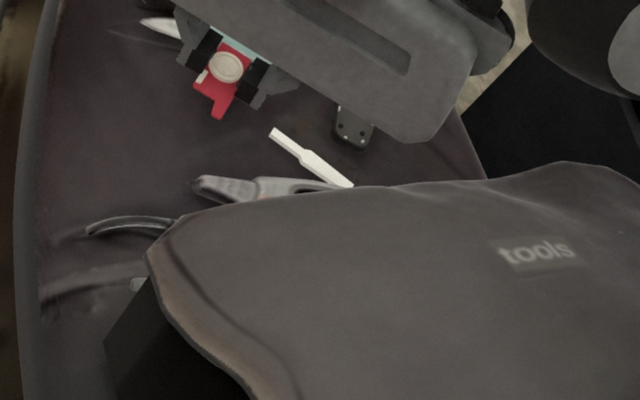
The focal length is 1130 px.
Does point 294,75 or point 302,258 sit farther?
point 294,75

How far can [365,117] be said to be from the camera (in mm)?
531

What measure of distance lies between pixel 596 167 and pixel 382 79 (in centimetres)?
11.2

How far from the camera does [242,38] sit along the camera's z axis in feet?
1.713

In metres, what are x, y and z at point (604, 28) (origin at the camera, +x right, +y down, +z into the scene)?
(0.092, -0.056, 0.365)

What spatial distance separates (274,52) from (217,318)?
165 millimetres

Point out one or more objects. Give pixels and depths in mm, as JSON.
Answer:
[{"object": "white pry strip", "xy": [312, 162], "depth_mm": 591}]

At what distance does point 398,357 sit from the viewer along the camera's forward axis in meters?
0.379

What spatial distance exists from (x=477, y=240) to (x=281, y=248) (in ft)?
0.241

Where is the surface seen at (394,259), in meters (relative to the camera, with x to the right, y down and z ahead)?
(0.027, 0.022, 0.410)

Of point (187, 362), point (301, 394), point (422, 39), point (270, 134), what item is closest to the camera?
point (301, 394)

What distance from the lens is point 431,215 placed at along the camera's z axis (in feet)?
1.426

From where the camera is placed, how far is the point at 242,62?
0.583 metres

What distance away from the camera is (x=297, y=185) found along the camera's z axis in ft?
1.828

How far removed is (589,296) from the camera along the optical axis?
41.4 centimetres

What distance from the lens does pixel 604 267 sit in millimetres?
434

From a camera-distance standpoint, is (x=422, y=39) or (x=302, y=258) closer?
(x=302, y=258)

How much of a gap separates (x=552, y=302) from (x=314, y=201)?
3.94 inches
